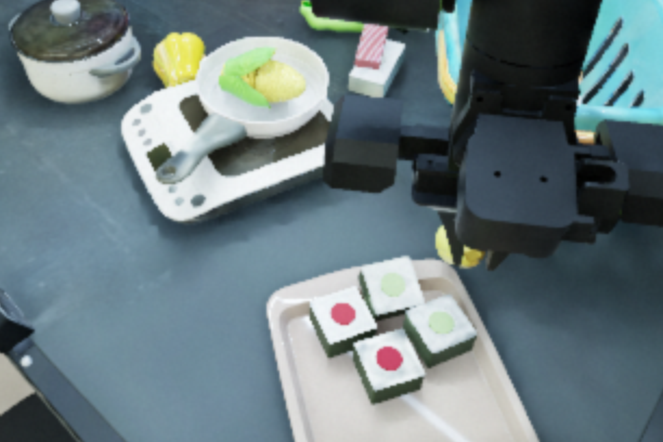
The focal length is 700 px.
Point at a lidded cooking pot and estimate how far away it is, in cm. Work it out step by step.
Position in the image: (94, 87)
Edge pixels: (31, 82), (140, 58)
Span in pixels = √((140 - 31)² + (82 - 58)²) = 112 px
True span ≈ 11.0 cm
Distance from the camera = focal length × true span / span in pixels = 700 × 11.0 / 112 = 68.8 cm
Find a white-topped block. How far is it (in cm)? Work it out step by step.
Position in the image: (443, 319)
Edge pixels: (426, 303), (453, 357)
Span in pixels = √((453 - 426)² + (357 - 303)²) = 60 px
True span ≈ 4.1 cm
Distance from the camera = focal length × true span / span in pixels = 700 × 4.1 / 60 = 47.8 cm
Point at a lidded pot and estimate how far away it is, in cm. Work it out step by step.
Position in the image: (89, 35)
Edge pixels: (11, 27), (129, 27)
Span in pixels = 129 - 11 = 118 px
True span ≈ 11.3 cm
Distance from the camera = focal length × true span / span in pixels = 700 × 11.3 / 118 = 67.0 cm
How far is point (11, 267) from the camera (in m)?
0.56
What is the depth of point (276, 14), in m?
0.81
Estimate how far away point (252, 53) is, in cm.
61.2
